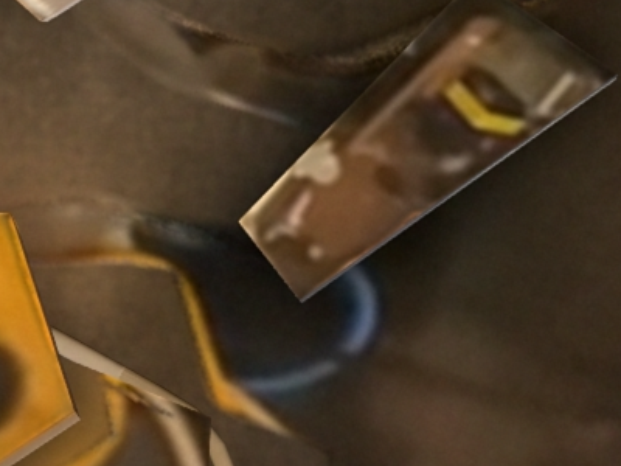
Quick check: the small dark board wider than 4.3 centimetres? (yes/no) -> no
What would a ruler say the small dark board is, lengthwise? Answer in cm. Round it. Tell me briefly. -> Looks like 8 centimetres.
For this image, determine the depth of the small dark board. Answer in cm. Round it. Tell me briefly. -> 46 centimetres or so.
